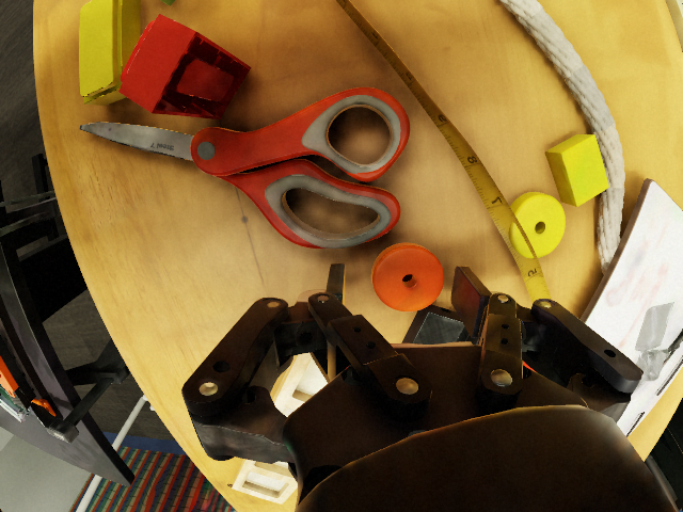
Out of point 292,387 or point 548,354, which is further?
point 292,387

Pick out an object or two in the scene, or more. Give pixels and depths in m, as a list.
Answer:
- red block (200,66): 0.100 m
- white rope (561,62): 0.120 m
- orange handled scissors (307,139): 0.141 m
- tape measure (457,141): 0.144 m
- orange bar (11,371): 0.222 m
- yellow disc (528,207): 0.150 m

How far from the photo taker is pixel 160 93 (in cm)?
8.8

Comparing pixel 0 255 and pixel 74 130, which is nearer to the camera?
pixel 74 130

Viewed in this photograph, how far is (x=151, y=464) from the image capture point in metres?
1.31

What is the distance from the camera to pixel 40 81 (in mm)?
135

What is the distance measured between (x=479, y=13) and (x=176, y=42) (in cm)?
14.4

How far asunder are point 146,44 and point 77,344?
6.401 feet

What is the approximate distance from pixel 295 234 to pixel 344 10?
0.382 ft

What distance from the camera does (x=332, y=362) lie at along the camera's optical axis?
0.336ft

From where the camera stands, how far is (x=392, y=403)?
67mm

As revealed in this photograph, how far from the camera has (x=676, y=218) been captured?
5.27 inches

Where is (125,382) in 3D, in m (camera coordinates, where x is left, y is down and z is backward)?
(1.167, 0.683, -1.398)

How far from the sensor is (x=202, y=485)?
1.18m

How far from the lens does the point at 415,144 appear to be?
5.99 inches

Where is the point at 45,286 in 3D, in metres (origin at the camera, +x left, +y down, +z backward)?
(0.408, 0.042, -0.317)

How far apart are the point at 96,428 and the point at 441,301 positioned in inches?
17.51

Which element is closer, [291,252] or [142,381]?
[291,252]
